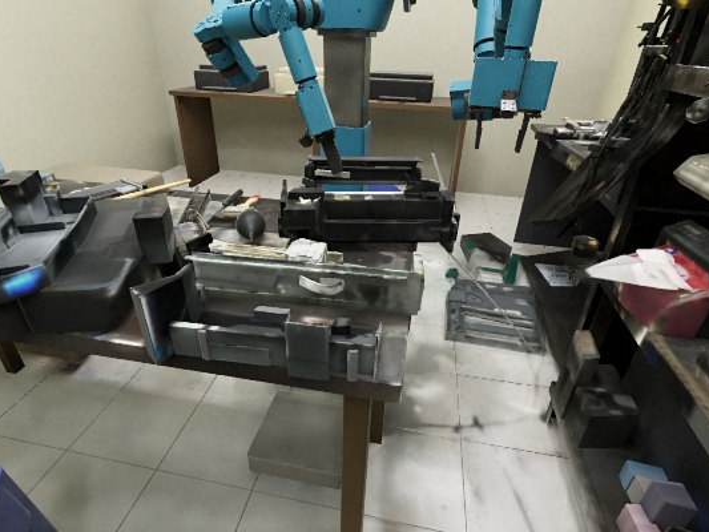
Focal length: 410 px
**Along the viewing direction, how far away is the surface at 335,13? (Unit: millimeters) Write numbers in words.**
one thousand ninety-eight millimetres

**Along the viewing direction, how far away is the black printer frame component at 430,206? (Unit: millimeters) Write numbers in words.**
seven hundred eighty millimetres

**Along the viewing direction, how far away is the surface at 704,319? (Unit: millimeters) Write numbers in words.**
seven hundred sixty-eight millimetres

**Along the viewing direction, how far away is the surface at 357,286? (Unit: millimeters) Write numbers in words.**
six hundred twelve millimetres

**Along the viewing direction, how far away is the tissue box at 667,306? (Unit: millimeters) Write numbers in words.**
seven hundred seventy-three millimetres

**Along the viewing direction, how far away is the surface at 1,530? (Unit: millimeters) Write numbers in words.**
six hundred ninety-four millimetres

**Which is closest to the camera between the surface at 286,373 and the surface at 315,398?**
the surface at 286,373

